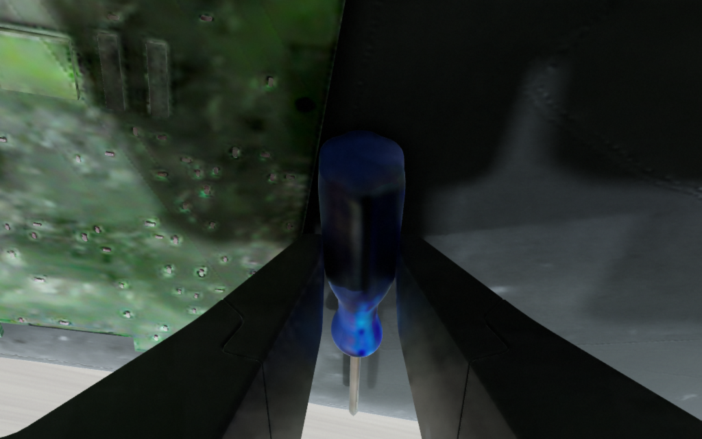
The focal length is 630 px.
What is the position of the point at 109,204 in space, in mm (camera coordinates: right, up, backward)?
(-46, 3, -121)

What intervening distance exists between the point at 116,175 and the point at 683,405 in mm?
181

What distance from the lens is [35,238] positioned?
0.13 meters

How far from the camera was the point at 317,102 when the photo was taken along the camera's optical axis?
102mm

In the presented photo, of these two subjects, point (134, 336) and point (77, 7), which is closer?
point (77, 7)

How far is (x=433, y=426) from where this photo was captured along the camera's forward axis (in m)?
0.10

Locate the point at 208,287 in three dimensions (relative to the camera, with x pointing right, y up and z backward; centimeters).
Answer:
(-3.1, -1.5, -14.0)

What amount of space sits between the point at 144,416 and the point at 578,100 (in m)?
0.08

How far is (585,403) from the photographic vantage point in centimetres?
6.4

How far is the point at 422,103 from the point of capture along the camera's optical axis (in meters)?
0.11

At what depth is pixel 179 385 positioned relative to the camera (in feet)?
0.22

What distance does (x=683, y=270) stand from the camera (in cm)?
14.3

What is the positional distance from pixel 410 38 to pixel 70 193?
2.73 inches

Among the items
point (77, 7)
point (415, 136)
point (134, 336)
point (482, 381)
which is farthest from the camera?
point (134, 336)

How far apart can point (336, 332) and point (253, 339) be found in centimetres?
7.0

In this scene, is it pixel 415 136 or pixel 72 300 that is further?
pixel 72 300

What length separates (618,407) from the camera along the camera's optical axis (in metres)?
0.06
